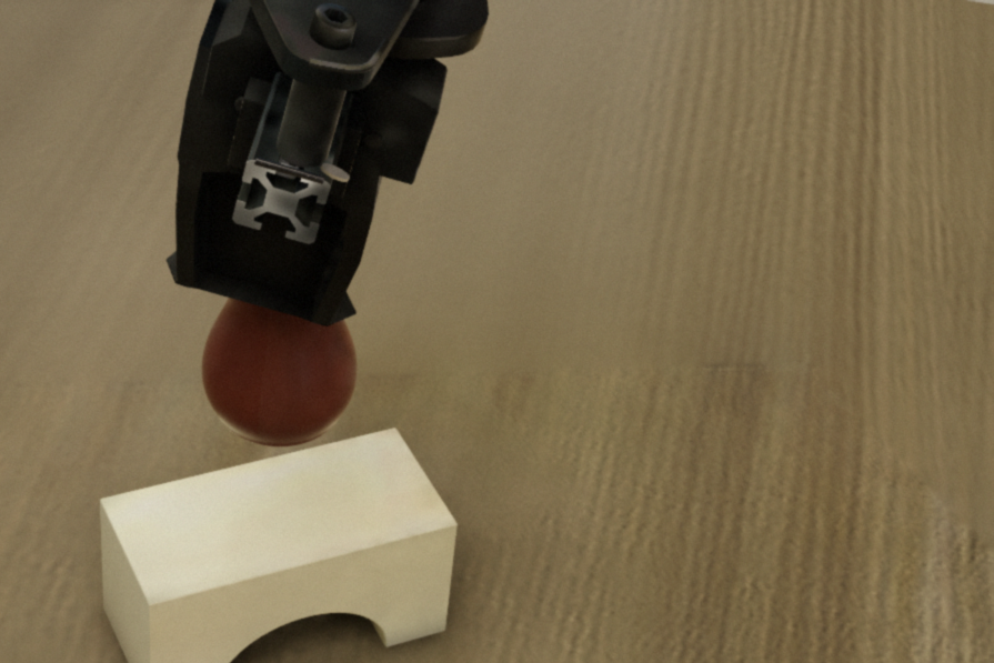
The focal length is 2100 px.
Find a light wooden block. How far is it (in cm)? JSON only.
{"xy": [183, 562], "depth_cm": 38.0}
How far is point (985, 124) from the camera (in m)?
0.571
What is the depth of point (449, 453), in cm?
45.3
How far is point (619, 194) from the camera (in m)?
0.533
